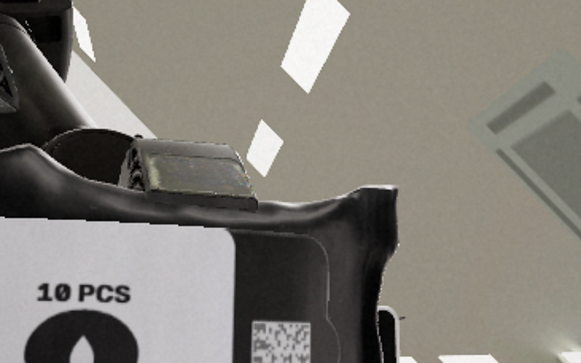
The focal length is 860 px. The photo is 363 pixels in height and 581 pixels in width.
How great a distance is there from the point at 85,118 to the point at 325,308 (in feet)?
1.136

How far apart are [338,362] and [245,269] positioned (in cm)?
3.2

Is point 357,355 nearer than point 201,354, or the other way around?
point 201,354

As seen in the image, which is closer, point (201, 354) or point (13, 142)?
point (201, 354)

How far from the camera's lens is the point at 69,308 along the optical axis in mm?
181

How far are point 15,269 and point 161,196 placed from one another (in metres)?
0.035

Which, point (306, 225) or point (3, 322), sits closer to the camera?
point (3, 322)

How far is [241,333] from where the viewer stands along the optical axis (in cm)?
19.0

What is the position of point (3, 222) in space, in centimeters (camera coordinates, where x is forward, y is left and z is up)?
(18.2, 6.0, -0.9)

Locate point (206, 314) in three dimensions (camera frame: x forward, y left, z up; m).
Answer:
(0.188, 0.018, -0.029)

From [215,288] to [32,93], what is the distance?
35.8 cm

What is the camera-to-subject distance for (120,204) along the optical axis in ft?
0.620

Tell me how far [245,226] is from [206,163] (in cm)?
2.6

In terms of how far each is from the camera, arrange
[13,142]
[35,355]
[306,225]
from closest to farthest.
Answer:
[35,355]
[306,225]
[13,142]

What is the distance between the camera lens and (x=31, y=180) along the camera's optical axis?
185 millimetres

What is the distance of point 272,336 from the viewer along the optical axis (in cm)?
19.2

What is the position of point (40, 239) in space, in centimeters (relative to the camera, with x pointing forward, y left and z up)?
(18.2, 5.3, -1.2)

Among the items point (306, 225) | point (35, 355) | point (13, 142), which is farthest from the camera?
point (13, 142)

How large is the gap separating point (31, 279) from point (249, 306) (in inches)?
1.85

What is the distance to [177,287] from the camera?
187mm

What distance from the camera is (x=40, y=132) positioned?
1.590 feet

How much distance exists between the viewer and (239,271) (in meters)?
0.192

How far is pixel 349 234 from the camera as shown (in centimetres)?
20.9
